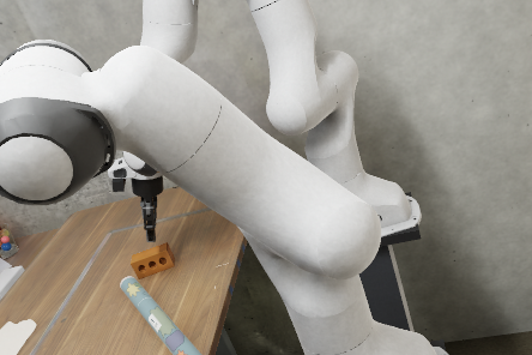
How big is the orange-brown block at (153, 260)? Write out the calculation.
Real size ≈ 10.6 cm
Opposite edges: (133, 268), (172, 253)
Size in the image = √((172 - 133)² + (268 - 253)²) = 42 px
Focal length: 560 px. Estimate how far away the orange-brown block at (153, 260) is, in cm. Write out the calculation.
Depth = focal length × real size / size in the image = 560 × 10.6 / 42 = 141.3 cm
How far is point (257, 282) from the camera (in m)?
2.066
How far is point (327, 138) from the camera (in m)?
1.160
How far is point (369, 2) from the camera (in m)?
1.514
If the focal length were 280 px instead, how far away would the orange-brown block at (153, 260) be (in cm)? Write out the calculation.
Depth = focal length × real size / size in the image = 280 × 10.6 / 42 = 70.7 cm
